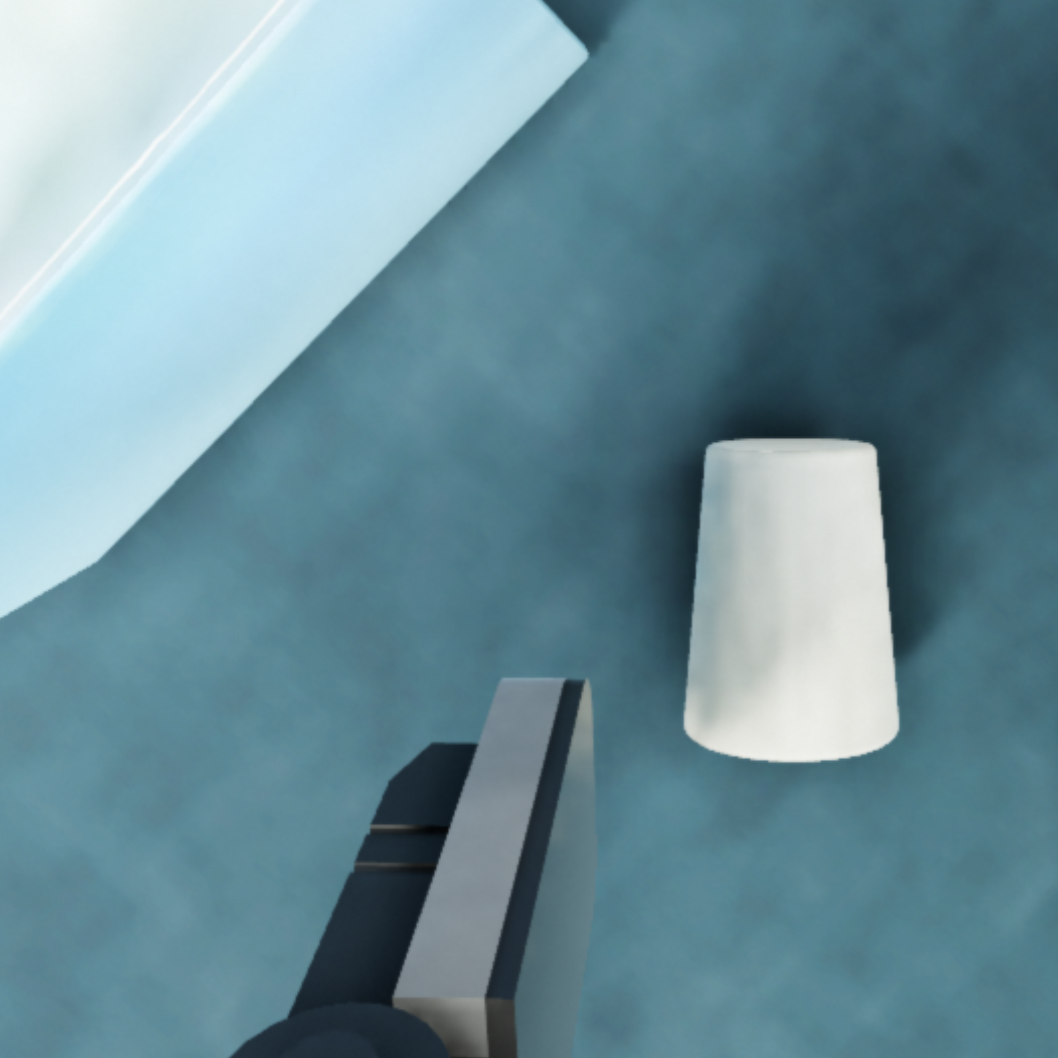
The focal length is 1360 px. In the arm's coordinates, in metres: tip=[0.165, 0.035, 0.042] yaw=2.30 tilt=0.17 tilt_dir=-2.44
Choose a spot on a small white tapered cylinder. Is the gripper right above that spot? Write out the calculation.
Small white tapered cylinder: pixel (817, 628)
Going straight down, the gripper lands at: (834, 749)
Error right in the image ≈ -0.001 m
Error up in the image ≈ 0.011 m
Image right, in the arm's axes = (cos(yaw), sin(yaw)) = (cos(2.30), sin(2.30)) = (-0.666, 0.746)
Image up, in the arm's axes = (-sin(yaw), cos(yaw)) = (-0.746, -0.666)
Move = error right · image right + error up · image up = -0.001 · (-0.666, 0.746) + 0.011 · (-0.746, -0.666) = (-0.008, -0.008) m
Target = tip + move = (0.165, 0.035) + (-0.008, -0.008) = (0.157, 0.027) m
Length of the move = √((-0.008)² + (-0.008)²) = 0.011 m
Lined up (within 0.02 m)? 0.011 < 0.02, so yes
